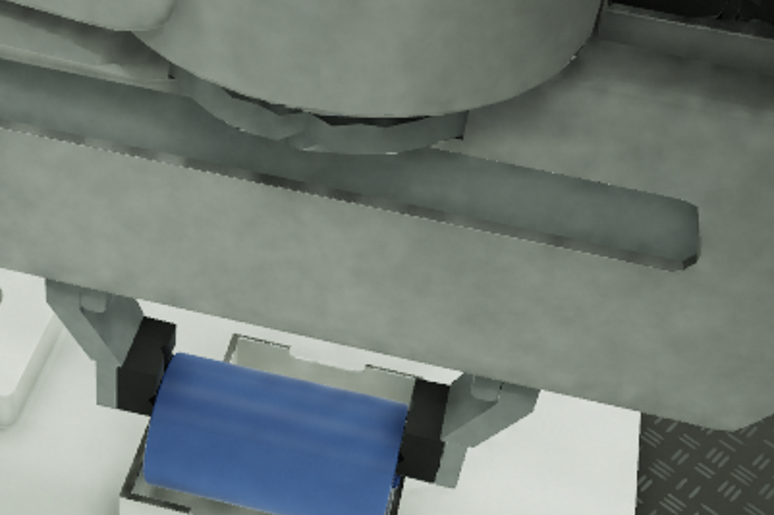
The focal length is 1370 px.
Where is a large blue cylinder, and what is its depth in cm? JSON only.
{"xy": [219, 429], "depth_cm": 31.5}
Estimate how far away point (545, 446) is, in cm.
37.8
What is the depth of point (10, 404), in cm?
35.9
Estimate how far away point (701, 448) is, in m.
0.392
